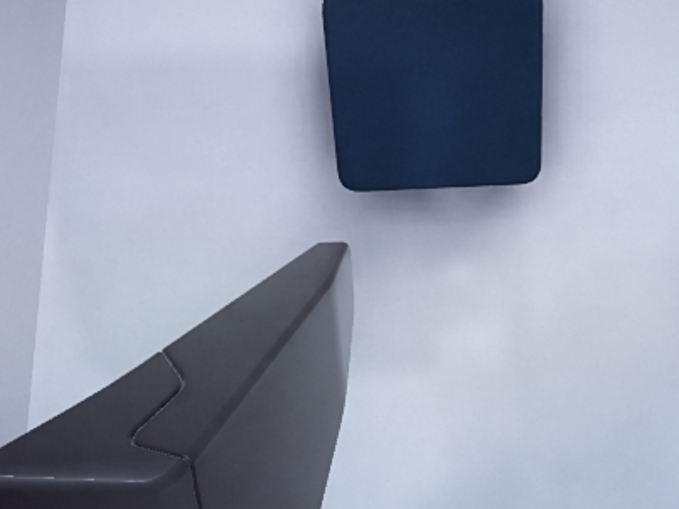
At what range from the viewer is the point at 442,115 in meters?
0.121

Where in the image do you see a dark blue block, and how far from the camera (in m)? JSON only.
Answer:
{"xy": [467, 54], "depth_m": 0.116}

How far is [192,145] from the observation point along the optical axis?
141 mm

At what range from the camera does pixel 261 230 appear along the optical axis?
14.8 cm

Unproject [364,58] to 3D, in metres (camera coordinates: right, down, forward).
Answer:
(0.004, -0.029, 0.118)

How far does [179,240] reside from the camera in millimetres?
150

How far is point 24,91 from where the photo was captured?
0.188 metres

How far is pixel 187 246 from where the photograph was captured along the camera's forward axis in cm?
15.1

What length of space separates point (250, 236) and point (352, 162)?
0.099ft

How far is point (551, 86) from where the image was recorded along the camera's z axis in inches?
5.12

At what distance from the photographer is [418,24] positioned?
0.115 metres

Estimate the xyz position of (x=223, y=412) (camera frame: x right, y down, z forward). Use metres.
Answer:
(-0.008, 0.012, 0.067)
